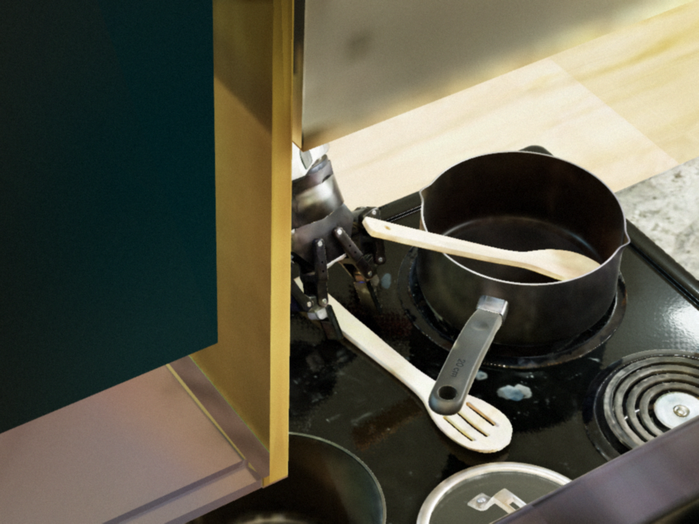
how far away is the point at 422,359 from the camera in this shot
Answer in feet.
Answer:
Around 6.0 ft.
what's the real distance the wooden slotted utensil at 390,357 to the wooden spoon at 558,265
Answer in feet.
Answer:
Approximately 0.7 ft.
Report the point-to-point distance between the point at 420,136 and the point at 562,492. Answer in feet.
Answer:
They're about 7.5 ft apart.
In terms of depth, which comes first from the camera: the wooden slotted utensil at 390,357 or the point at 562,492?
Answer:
The point at 562,492, by the look of it.
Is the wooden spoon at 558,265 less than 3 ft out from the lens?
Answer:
No.
